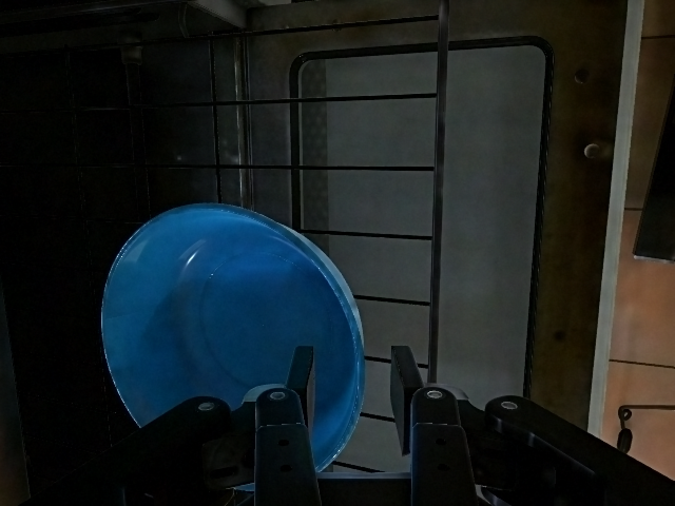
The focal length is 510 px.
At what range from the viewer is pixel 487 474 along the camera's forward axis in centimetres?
13.1

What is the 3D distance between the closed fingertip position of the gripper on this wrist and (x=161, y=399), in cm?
9.6

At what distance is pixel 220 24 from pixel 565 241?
218mm

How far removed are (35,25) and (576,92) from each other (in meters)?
0.287

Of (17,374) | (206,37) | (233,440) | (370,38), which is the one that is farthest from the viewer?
(17,374)

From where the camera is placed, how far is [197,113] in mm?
313

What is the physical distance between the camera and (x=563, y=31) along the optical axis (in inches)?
9.43

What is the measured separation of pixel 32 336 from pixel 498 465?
38.6cm

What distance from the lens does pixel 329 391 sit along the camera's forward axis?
0.219m

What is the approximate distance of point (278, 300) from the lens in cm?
22.2

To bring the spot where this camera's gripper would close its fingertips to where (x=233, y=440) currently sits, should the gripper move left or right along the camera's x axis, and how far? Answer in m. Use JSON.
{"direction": "left", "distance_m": 0.032}

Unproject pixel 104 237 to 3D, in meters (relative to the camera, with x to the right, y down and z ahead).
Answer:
(-0.162, -0.011, 0.355)

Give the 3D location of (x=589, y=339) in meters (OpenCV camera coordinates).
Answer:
(0.128, 0.044, 0.260)

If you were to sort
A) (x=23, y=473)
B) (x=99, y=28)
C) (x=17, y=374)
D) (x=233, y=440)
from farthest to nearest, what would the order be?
(x=17, y=374) → (x=99, y=28) → (x=23, y=473) → (x=233, y=440)

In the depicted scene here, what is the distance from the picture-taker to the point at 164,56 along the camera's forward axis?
314 millimetres

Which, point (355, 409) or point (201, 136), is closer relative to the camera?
point (355, 409)

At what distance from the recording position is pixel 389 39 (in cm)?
26.5

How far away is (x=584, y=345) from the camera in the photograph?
0.856 ft

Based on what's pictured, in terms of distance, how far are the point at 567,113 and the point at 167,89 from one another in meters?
0.232

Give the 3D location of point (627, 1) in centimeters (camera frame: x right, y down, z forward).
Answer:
(13.1, -11.4, 23.0)

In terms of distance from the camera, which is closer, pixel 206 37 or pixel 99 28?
pixel 206 37

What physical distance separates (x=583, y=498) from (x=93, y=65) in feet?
1.160

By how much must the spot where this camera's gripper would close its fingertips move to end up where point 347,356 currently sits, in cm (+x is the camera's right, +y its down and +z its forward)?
(-0.1, 0.1, 2.8)

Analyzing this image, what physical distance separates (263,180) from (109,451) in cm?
20.9

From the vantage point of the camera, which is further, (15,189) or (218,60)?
(15,189)

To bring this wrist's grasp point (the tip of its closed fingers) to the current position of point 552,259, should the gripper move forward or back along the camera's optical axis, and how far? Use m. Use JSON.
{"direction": "forward", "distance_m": 0.074}

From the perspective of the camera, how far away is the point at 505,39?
0.815ft
